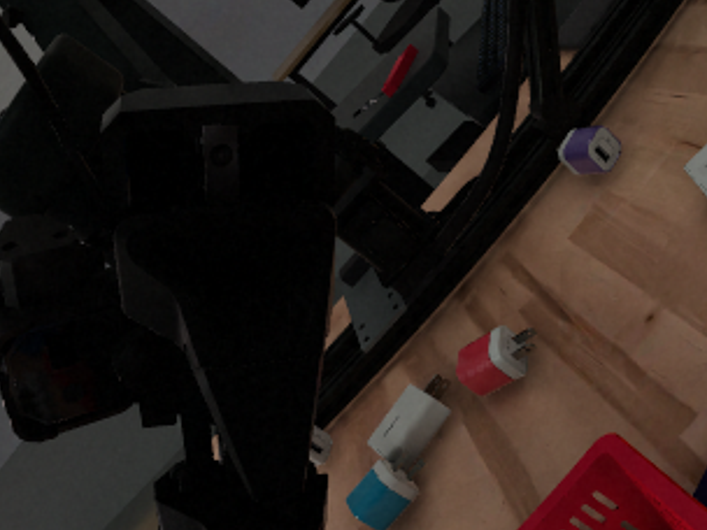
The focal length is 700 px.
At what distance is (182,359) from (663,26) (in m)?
0.48

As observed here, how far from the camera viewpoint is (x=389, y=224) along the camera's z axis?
1.731 ft

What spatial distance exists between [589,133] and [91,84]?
0.34 meters

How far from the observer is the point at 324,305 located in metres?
0.17

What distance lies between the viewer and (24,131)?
23.1 centimetres

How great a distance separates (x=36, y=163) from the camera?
23.9 cm

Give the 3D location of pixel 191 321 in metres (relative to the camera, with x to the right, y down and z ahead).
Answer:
(-0.039, 0.014, 0.164)

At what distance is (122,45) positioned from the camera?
0.36 meters

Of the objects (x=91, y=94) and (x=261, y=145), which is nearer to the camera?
(x=261, y=145)

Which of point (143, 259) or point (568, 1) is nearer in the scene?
point (143, 259)

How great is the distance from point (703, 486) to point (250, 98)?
0.22 meters

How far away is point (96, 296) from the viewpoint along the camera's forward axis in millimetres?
216

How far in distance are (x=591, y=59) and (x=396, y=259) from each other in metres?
0.25

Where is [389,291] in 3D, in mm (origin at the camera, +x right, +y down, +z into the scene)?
(31, 23, 593)

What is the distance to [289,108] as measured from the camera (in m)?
0.17

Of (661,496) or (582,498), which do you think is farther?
(582,498)

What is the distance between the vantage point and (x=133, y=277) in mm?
174
